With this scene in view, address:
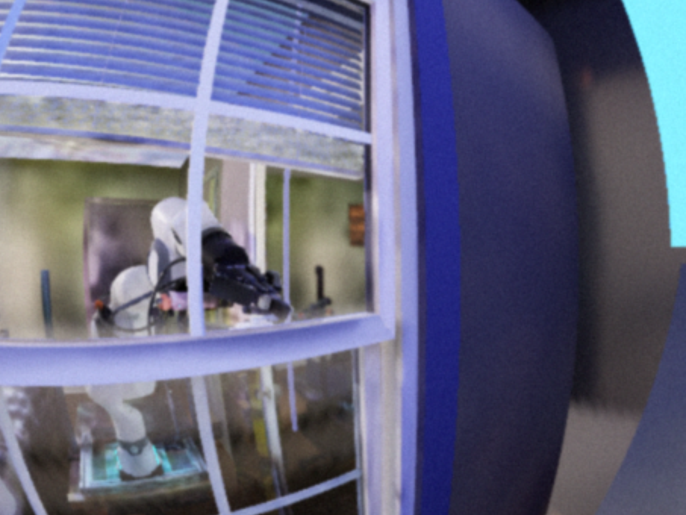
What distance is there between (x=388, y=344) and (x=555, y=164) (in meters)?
1.083

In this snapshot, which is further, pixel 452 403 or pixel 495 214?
pixel 495 214

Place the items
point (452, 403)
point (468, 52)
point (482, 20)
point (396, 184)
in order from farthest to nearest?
point (482, 20), point (468, 52), point (452, 403), point (396, 184)

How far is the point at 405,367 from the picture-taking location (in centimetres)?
50.5

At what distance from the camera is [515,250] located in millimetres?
936

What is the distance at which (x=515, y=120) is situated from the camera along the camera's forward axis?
0.959m

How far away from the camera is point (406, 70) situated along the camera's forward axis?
50.3 centimetres

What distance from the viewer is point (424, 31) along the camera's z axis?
0.505 metres

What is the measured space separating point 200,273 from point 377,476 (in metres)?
0.464

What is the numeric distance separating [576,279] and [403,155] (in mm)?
1233

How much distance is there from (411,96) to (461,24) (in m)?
0.547

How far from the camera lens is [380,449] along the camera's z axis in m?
0.548

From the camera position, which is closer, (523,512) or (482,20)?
(482,20)

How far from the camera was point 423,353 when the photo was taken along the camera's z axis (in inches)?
20.13

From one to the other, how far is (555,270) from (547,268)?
0.079 m

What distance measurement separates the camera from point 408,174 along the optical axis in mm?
505

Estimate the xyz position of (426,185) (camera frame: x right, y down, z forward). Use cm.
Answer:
(12.3, -10.6, 50.2)

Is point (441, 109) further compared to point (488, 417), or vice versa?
point (488, 417)

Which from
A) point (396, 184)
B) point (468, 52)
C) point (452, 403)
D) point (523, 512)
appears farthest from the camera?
point (523, 512)

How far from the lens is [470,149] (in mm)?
803

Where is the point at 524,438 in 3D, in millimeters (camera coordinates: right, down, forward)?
(635, 674, 1041)

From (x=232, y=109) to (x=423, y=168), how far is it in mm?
284

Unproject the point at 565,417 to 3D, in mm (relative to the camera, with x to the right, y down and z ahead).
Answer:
(1022, 784, 1310)
